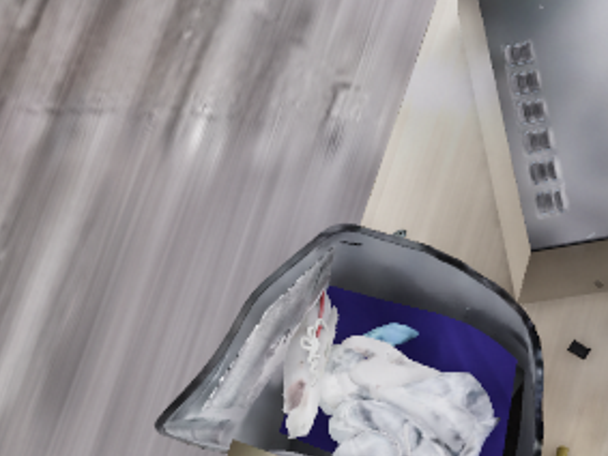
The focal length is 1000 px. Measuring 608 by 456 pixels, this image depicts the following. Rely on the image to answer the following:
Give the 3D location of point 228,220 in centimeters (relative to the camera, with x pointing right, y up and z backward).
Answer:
(-19.0, 1.8, -251.2)

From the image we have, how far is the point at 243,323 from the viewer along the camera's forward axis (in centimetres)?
121.5

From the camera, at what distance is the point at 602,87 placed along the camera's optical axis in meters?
1.274

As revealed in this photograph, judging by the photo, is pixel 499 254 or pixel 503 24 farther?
pixel 499 254

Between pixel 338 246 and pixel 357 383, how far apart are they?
0.582ft

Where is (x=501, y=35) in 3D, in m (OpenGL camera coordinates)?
(0.247, 0.242, -1.314)

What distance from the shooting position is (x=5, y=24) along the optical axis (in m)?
2.771

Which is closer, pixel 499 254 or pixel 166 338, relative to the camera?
pixel 499 254

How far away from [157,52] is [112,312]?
0.716 metres

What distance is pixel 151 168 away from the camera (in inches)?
101.63

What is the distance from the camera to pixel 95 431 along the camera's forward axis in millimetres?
2387

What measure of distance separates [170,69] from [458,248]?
135.7cm

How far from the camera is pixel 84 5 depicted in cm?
275.6

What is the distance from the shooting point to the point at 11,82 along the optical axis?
8.899ft

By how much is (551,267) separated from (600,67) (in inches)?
9.93

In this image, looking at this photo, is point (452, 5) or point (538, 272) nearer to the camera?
point (538, 272)

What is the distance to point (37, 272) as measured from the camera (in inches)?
99.73

